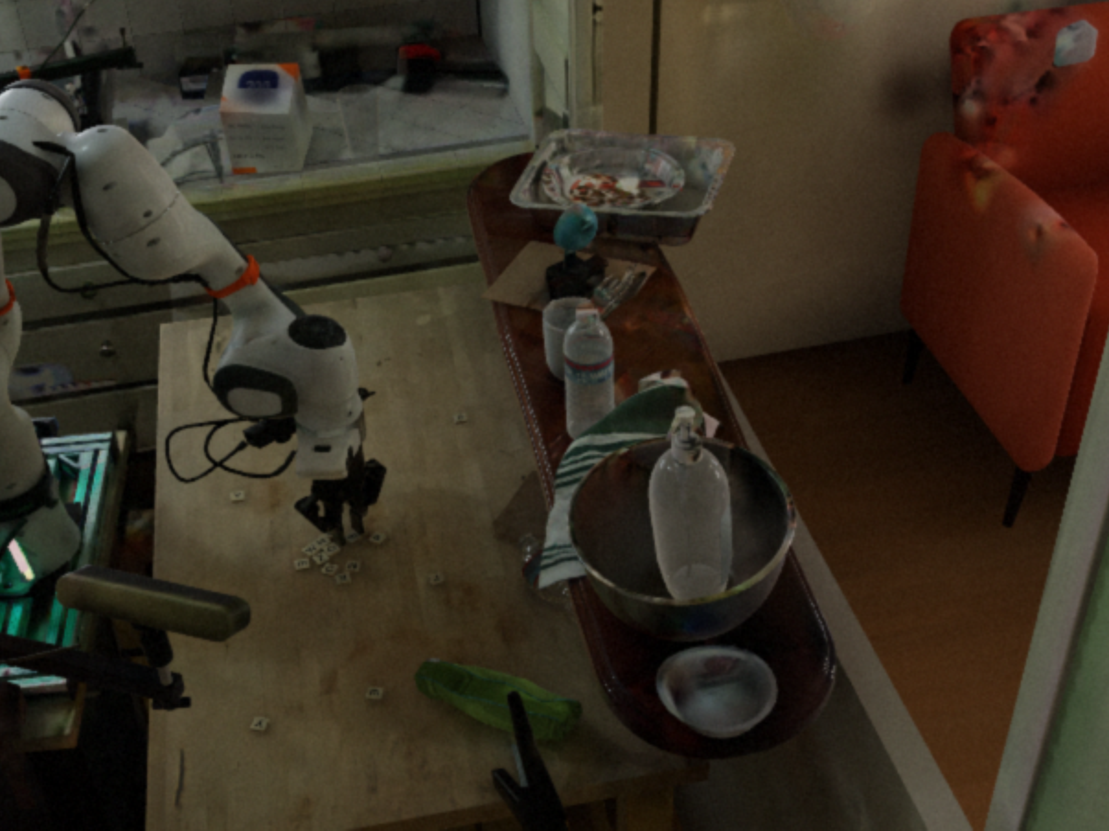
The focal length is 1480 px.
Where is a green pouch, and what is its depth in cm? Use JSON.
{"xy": [488, 694], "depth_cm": 182.9}
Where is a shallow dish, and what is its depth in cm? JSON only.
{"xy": [714, 690], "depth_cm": 162.2}
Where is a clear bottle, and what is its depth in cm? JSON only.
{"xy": [701, 489], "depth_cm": 159.5}
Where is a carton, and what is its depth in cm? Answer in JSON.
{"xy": [254, 114], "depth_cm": 280.0}
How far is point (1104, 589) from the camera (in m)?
1.104
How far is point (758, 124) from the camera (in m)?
3.480
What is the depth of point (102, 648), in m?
3.143
